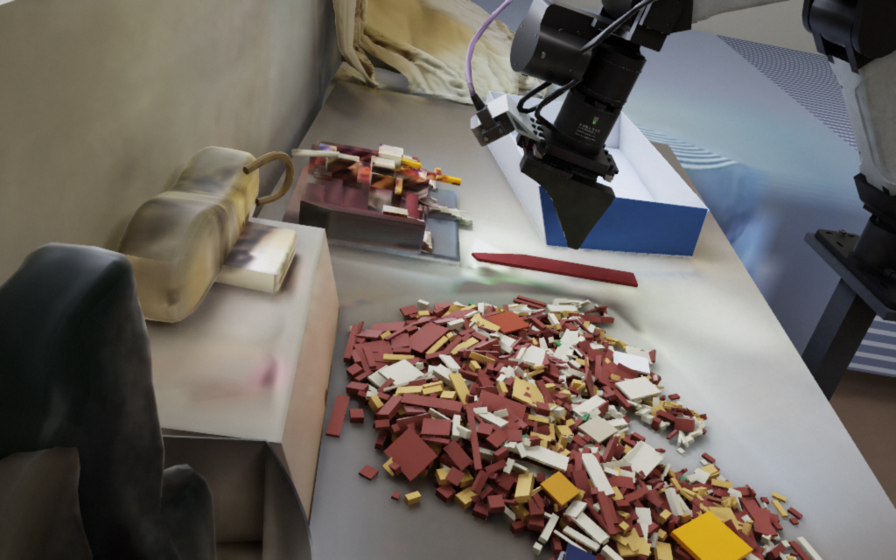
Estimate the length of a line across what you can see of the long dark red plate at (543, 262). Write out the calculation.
True span ~ 19.3 cm
Opposite edges: (471, 252), (636, 280)
Apparent span = sqrt((636 - 471)**2 + (280 - 252)**2) = 167 px
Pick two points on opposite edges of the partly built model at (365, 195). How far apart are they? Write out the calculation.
True span ~ 21.2 cm
Opposite edges: (296, 184), (467, 212)
Apparent span = sqrt((467 - 296)**2 + (212 - 184)**2) = 173 px
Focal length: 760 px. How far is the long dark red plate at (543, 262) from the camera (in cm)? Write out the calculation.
Distance = focal length * true span / apparent span = 760 * 19.3 / 167 = 87.8 cm
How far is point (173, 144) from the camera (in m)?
0.636
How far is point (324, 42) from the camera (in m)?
1.339
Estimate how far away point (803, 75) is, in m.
2.315
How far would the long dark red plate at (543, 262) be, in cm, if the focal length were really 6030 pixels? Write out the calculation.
Distance = focal length * true span / apparent span = 6030 * 19.3 / 167 = 696.9 cm
